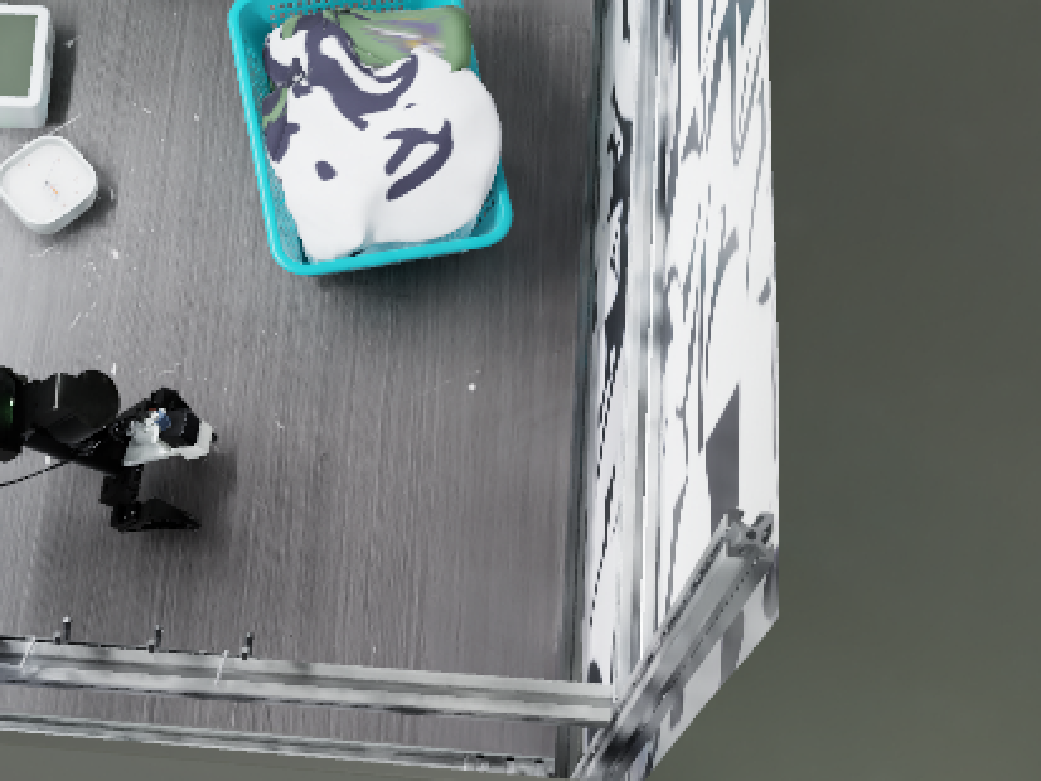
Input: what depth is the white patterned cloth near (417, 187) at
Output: About 7.4 feet
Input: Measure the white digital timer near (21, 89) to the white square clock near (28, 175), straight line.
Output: About 0.3 feet
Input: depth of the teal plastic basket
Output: About 7.4 feet
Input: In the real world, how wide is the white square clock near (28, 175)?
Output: About 0.3 feet
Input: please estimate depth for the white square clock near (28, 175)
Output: About 7.6 feet
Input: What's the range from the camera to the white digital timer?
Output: About 7.7 feet
